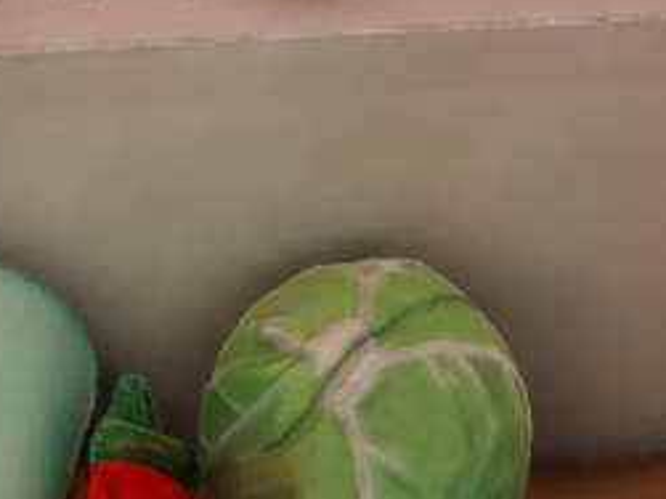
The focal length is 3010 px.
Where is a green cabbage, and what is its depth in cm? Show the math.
Location: (401, 418)
Endpoints: (199, 449), (530, 449)
Apparent span = 530 − 199 = 331 px
Physical span ≈ 5.6 cm
Distance = focal length × physical span ÷ apparent span = 3010 × 5.6 ÷ 331 = 50.9 cm
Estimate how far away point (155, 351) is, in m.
0.541
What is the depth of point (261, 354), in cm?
50.3
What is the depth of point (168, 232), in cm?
52.4
